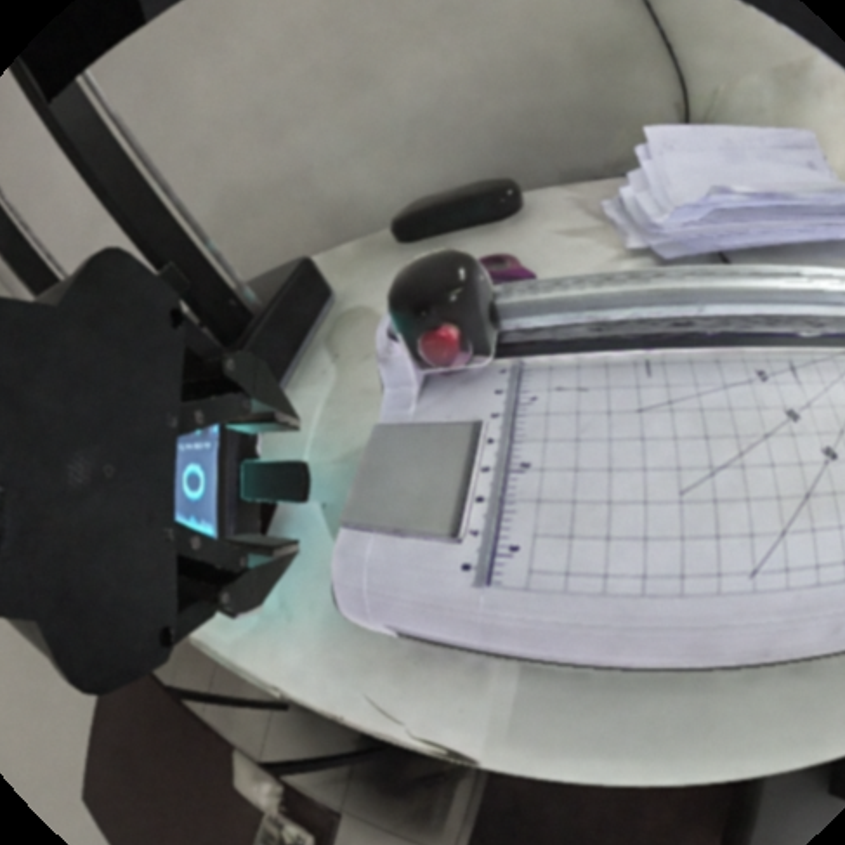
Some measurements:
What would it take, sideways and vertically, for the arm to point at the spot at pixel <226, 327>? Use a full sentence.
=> The horizontal and vertical correction to target the spot at pixel <226, 327> is 11.3 centimeters left and 12.5 centimeters up.
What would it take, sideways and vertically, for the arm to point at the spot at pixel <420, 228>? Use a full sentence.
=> The horizontal and vertical correction to target the spot at pixel <420, 228> is 3.1 centimeters right and 27.1 centimeters up.
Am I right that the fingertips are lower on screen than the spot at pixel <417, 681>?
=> No.
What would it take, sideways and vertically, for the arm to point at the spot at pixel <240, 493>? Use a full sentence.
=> The horizontal and vertical correction to target the spot at pixel <240, 493> is 3.0 centimeters left and 0.5 centimeters down.
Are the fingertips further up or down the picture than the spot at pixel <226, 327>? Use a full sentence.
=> In the picture, the fingertips appear further down.
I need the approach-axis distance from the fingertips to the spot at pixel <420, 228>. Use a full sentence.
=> The approach-axis offset between the TCP and the spot at pixel <420, 228> is 18.3 centimeters.
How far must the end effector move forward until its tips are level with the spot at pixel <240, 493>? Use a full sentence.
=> To be level with the spot at pixel <240, 493>, the gripper must still advance 1.4 centimeters.
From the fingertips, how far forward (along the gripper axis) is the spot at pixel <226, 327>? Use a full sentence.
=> Measured along the approach axis, the fingertips are short of the spot at pixel <226, 327> by 8.6 centimeters.
